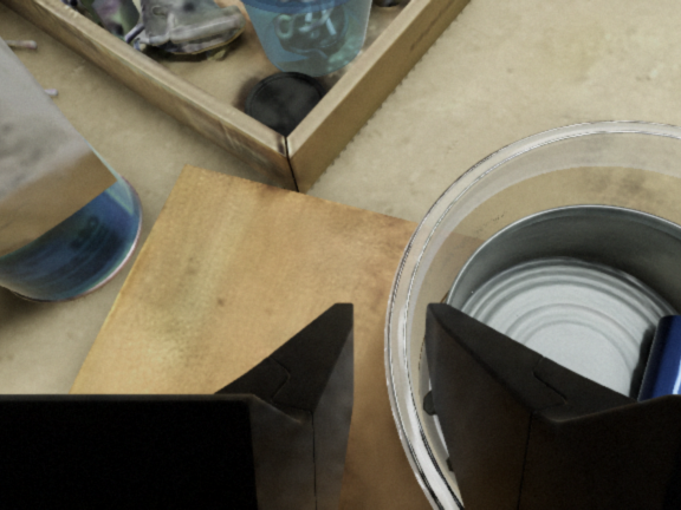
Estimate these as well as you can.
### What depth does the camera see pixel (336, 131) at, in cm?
around 21 centimetres

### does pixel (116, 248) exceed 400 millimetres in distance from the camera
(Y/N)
N

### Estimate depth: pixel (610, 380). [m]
around 0.15 metres

